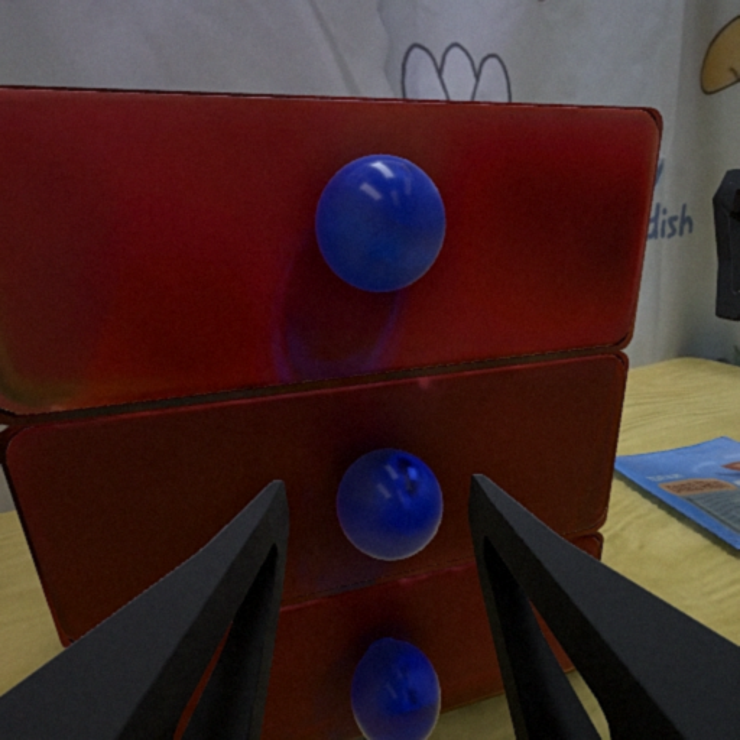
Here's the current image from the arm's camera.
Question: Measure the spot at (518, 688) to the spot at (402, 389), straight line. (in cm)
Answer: Around 7.5 cm.

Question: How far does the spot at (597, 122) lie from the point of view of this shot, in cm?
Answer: Around 12.1 cm.

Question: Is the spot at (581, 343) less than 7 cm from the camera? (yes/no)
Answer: No.

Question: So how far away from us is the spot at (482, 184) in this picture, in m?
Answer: Around 0.117 m.

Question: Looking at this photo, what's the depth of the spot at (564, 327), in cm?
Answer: Around 13.7 cm.

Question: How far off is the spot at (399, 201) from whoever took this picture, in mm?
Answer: Around 84 mm.

